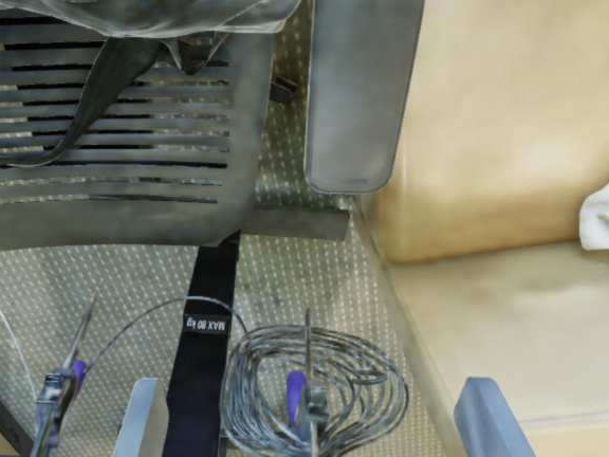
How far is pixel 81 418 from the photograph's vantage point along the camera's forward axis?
4.256 ft

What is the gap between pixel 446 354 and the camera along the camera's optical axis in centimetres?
49.0

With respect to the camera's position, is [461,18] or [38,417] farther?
[461,18]

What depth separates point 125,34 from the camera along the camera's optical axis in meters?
0.148

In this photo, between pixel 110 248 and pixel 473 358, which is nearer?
pixel 473 358

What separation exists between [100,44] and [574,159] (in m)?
0.592

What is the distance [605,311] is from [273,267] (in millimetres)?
703

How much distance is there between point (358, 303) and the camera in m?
1.151

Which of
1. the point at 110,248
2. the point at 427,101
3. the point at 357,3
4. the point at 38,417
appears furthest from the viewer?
the point at 110,248

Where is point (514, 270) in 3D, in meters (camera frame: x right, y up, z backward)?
(0.293, -0.059, -0.597)

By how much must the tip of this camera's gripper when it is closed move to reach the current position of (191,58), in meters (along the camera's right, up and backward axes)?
(-0.121, 0.221, -0.286)

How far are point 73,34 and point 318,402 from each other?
0.454 m

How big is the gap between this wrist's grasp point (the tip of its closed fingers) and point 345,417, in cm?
35.8

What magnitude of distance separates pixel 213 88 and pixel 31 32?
202 mm

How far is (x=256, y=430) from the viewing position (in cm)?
37.6

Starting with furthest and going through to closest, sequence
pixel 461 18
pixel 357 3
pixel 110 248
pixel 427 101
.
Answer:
1. pixel 110 248
2. pixel 427 101
3. pixel 461 18
4. pixel 357 3

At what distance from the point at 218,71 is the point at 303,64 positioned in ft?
1.462

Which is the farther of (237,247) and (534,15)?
(237,247)

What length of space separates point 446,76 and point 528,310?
30.4 cm

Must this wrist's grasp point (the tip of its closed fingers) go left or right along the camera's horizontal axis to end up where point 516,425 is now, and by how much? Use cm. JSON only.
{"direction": "right", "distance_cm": 5.0}

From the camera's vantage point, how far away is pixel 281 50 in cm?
80.2

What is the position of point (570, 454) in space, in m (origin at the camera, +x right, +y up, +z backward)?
(0.267, -0.228, -0.434)

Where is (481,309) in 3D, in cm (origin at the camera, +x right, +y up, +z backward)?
(22.6, -10.4, -54.2)

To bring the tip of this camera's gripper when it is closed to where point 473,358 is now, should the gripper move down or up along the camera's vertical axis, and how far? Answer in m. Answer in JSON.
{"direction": "down", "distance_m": 0.107}

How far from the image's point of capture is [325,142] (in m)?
0.225

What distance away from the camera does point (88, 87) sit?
400 millimetres

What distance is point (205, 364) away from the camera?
0.524 metres
